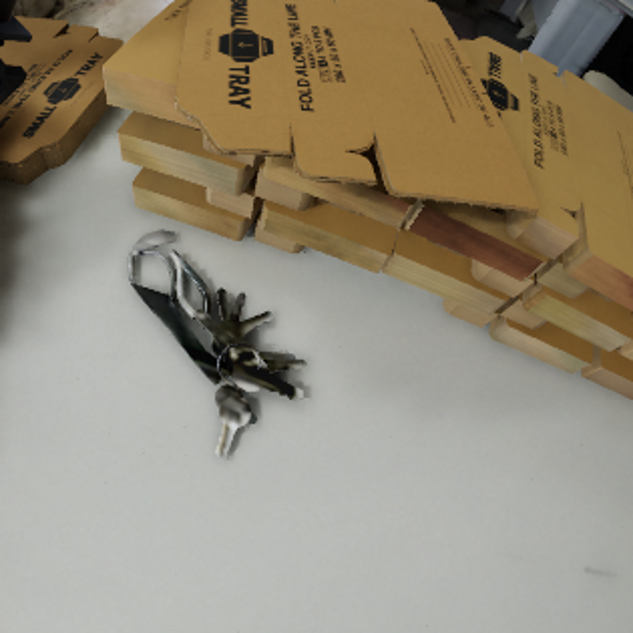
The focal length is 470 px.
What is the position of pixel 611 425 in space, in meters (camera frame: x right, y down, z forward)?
(0.299, 0.105, 0.404)

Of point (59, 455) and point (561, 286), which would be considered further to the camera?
point (561, 286)

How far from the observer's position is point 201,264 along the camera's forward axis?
14.90 inches

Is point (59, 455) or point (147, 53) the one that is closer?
point (147, 53)

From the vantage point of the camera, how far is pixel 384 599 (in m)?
0.30

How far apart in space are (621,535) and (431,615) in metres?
0.22

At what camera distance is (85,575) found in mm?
261

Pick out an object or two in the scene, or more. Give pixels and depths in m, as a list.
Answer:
- brown cardboard blank (427, 139): 0.273 m

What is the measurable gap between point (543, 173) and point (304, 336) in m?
0.22

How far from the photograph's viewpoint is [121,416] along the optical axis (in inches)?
12.34

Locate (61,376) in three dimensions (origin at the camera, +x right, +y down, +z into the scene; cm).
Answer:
(-19.0, 4.3, 31.4)

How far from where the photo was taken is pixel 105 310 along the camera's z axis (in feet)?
1.13

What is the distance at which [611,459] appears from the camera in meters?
0.39

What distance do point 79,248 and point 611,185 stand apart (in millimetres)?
441

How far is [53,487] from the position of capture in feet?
0.92

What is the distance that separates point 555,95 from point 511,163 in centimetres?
15.5

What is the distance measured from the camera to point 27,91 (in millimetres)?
383

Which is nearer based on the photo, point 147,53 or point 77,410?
point 147,53
